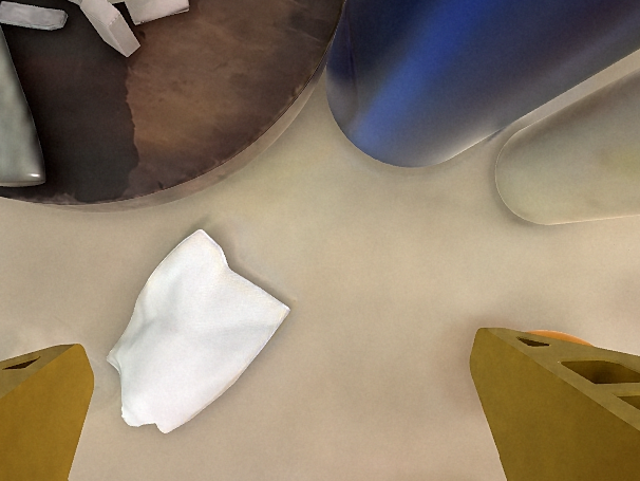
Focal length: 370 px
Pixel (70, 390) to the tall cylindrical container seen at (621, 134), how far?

22.3 cm

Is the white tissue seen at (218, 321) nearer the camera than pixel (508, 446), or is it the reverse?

pixel (508, 446)

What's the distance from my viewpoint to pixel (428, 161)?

24.4 cm

